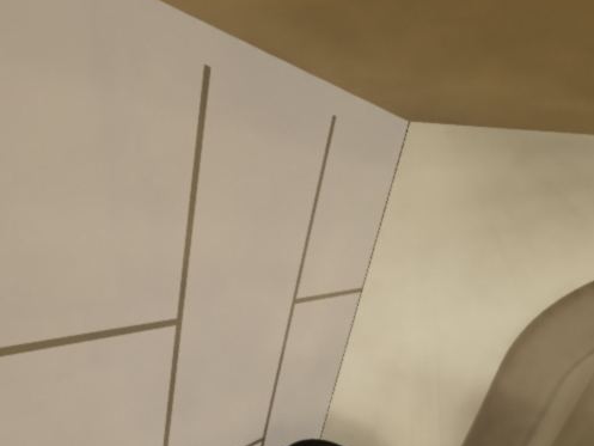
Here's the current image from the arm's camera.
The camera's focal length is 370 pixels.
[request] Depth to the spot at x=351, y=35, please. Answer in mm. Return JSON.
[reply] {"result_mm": 62}
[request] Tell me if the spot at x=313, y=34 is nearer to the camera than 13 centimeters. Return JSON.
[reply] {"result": true}
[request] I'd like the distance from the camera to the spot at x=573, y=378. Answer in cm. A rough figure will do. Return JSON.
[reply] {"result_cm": 10}
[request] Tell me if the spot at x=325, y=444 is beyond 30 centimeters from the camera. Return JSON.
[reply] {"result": false}
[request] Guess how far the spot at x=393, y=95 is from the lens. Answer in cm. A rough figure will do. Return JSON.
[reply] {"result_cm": 9}
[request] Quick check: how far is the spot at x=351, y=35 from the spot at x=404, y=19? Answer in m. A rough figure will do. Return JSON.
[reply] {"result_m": 0.01}
